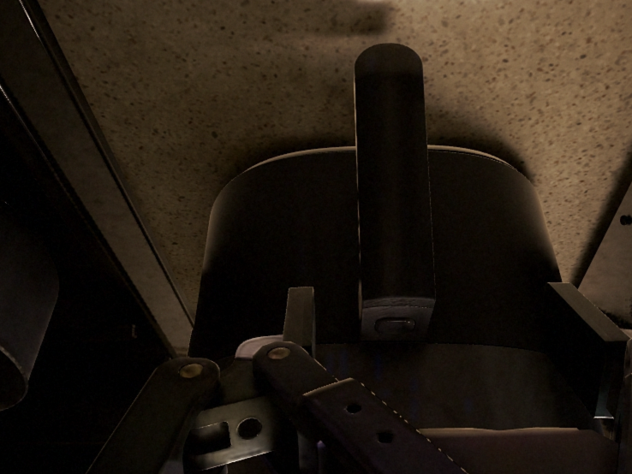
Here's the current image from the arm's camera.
<question>Is it the case that point (x=402, y=399) is closer to the camera than point (x=453, y=129)? Write 1 for yes and 0 for no.</question>
<answer>1</answer>
<question>Find the real distance, not the image one, between point (x=2, y=311) and point (x=373, y=228). In centimetres, please.</question>
<answer>22.0 centimeters</answer>
<question>Along the viewing direction, how far away is point (x=373, y=228) (centimetres)?</question>
<answer>25.1 centimeters</answer>
<question>Looking from the camera, how much further away is point (x=77, y=449) than point (x=99, y=133) (centimetres)?</question>
<answer>7.9 centimeters</answer>
<question>Does point (x=612, y=364) lie beyond 30 centimeters of the camera? Write 1 for yes and 0 for no.</question>
<answer>0</answer>
